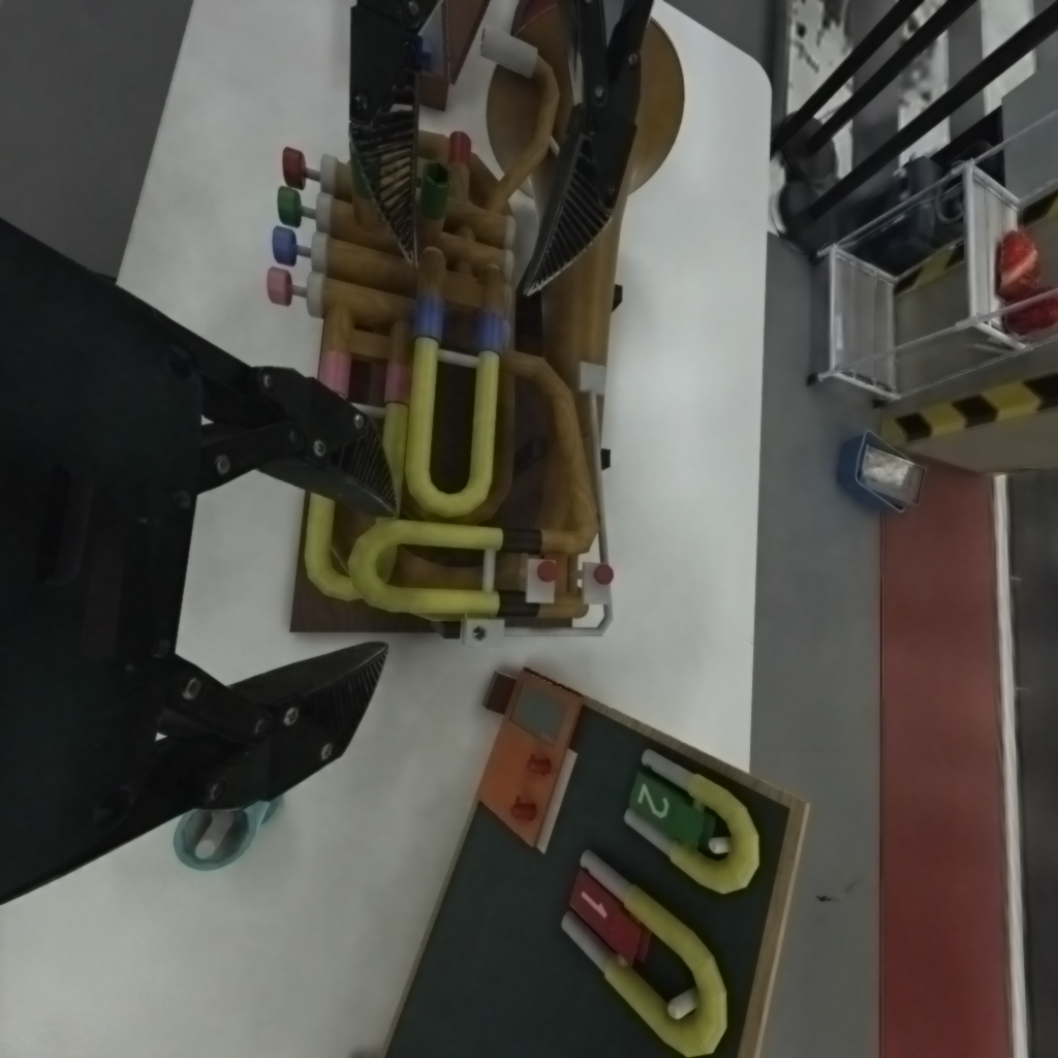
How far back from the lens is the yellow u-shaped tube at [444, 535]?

~22.0 centimeters

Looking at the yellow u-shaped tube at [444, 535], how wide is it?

~4.5 centimeters

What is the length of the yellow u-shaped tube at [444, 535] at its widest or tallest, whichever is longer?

~7.2 centimeters

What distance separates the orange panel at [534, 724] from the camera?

~33.7 centimeters

